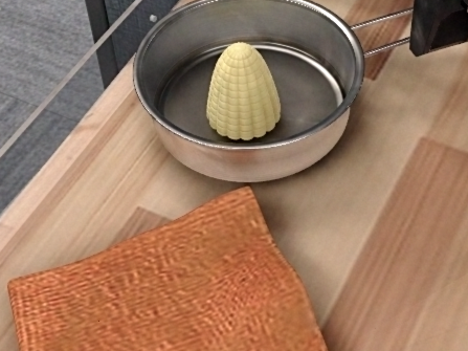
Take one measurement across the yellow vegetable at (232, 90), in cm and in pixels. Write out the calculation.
Actual size: about 2.9 cm
Opposite edges: (209, 88), (277, 94)
Size in pixels = sqrt((277 - 209)^2 + (94 - 88)^2) = 68 px
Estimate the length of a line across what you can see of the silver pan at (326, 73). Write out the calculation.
Actual size: about 9.2 cm
Opposite edges: (133, 72), (355, 98)
Size in pixels = sqrt((355 - 133)^2 + (98 - 72)^2) = 224 px
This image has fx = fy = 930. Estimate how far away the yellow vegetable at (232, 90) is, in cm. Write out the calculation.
Distance from the camera = focal length * actual size / size in pixels = 930 * 2.9 / 68 = 39.7 cm
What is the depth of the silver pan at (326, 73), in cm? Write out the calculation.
Distance from the camera = focal length * actual size / size in pixels = 930 * 9.2 / 224 = 38.2 cm
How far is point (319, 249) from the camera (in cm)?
35.5
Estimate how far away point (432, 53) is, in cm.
42.6
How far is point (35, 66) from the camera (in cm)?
131.6
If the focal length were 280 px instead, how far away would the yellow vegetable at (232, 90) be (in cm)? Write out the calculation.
Distance from the camera = focal length * actual size / size in pixels = 280 * 2.9 / 68 = 11.9 cm
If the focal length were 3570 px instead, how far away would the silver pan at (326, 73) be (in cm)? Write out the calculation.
Distance from the camera = focal length * actual size / size in pixels = 3570 * 9.2 / 224 = 146.6 cm
